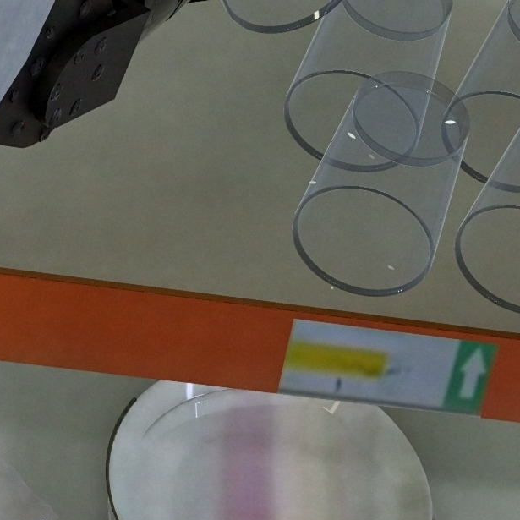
**Question:** More than 3.1 cm wide: is that true of the clear drinking glass at pixel (373, 228)?
**Answer:** yes

**Question:** Work out how long the clear drinking glass at pixel (373, 228) is.
**Answer:** 10.2 cm

